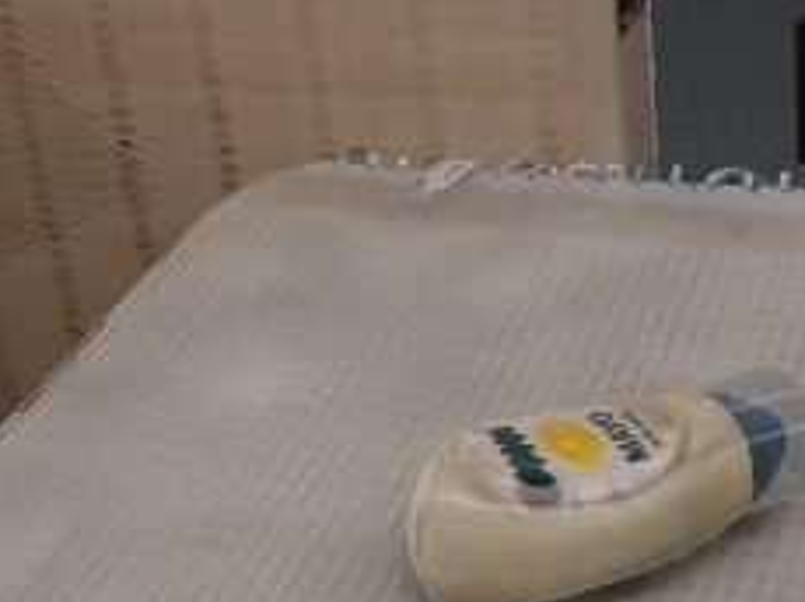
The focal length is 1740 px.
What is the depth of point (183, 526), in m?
0.660
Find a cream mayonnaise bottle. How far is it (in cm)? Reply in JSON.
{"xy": [666, 488], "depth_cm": 58.4}
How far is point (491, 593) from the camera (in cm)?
57.6
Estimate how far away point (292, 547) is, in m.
0.639
